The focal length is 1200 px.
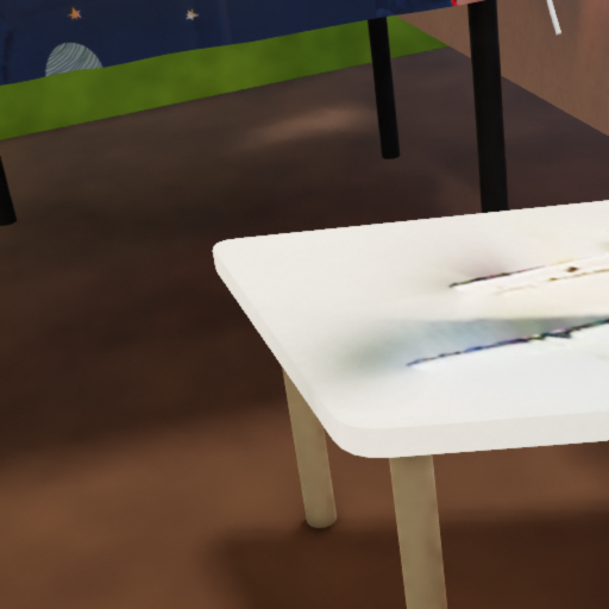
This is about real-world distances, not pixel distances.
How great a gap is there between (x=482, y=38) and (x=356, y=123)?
812mm

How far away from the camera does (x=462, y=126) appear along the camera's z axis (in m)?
1.860

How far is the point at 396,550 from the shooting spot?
97.1 centimetres

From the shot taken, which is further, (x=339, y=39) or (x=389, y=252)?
(x=339, y=39)

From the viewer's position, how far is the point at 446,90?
2.030 metres

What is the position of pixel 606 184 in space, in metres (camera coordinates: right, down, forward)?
(0.399, -0.158, 1.583)

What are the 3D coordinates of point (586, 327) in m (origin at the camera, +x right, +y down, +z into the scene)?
(0.175, 0.014, 0.740)

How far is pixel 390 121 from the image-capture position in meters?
1.749

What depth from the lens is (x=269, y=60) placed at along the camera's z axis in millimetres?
2183

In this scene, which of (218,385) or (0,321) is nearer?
(218,385)

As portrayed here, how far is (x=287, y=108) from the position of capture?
6.750 feet

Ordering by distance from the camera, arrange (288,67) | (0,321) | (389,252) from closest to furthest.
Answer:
1. (389,252)
2. (0,321)
3. (288,67)

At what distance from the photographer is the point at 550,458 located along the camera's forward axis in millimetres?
1056

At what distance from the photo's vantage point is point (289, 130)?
195.4 cm

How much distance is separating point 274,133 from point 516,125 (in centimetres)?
39.2

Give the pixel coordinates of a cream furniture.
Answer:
(493, 340)

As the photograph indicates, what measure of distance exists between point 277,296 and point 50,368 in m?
0.563

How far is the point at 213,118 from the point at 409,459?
143.8 cm
